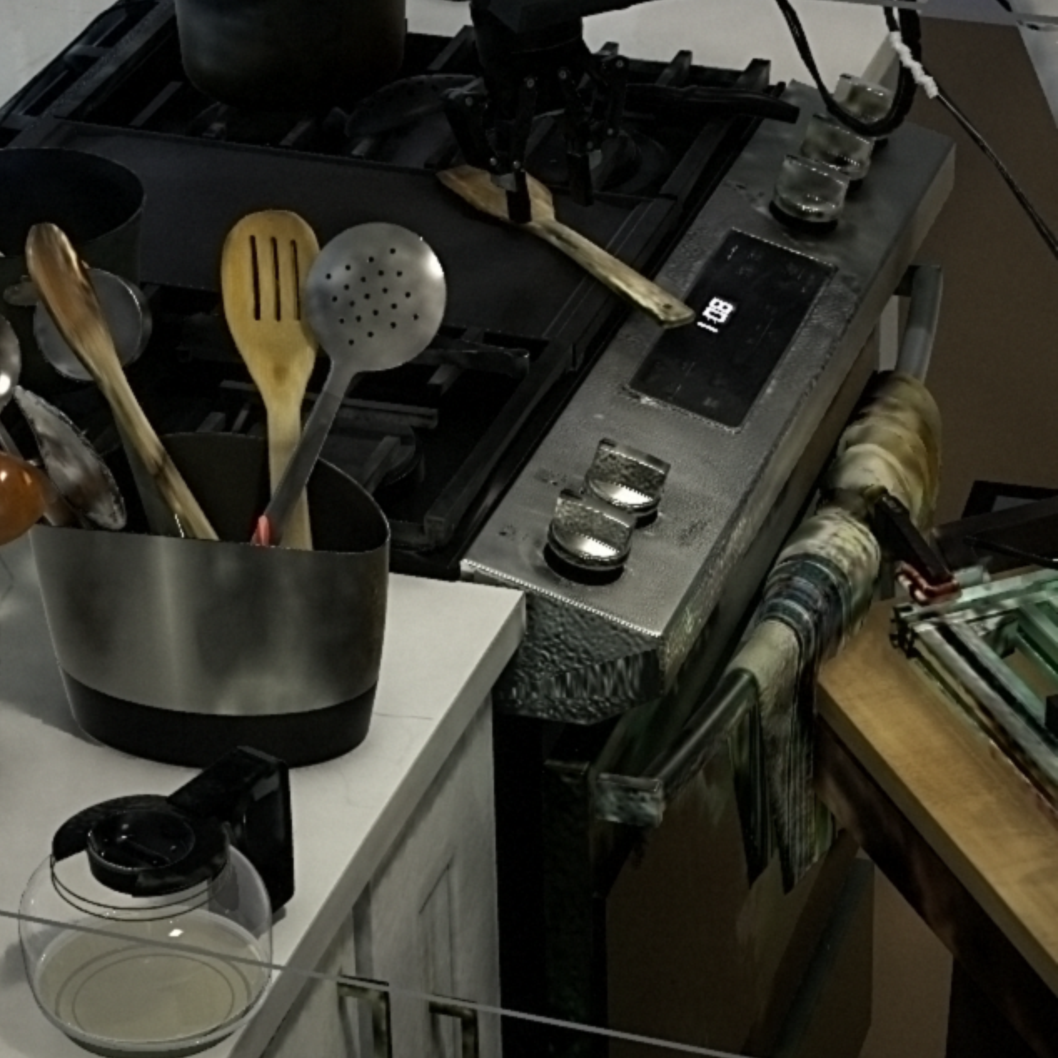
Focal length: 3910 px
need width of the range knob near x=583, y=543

5 cm

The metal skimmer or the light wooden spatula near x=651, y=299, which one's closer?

the metal skimmer

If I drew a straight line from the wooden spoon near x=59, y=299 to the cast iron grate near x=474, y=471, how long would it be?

36 cm

